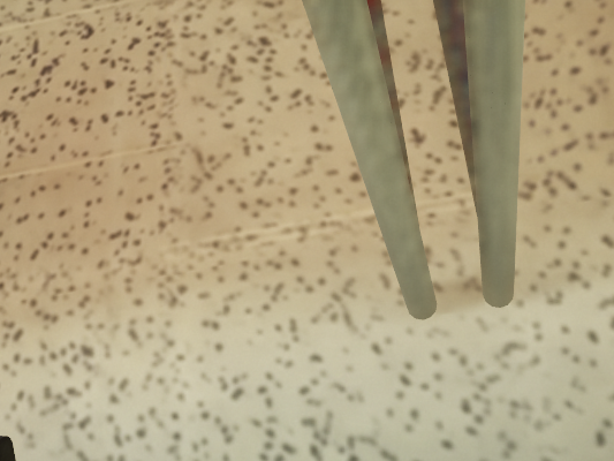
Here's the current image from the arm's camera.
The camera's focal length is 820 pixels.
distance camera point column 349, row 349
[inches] 30.0 inches
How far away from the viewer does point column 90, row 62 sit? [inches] 38.0 inches
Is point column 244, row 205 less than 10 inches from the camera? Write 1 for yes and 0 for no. 0
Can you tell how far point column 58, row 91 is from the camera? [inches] 37.7 inches
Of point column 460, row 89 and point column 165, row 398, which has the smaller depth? Point column 460, row 89
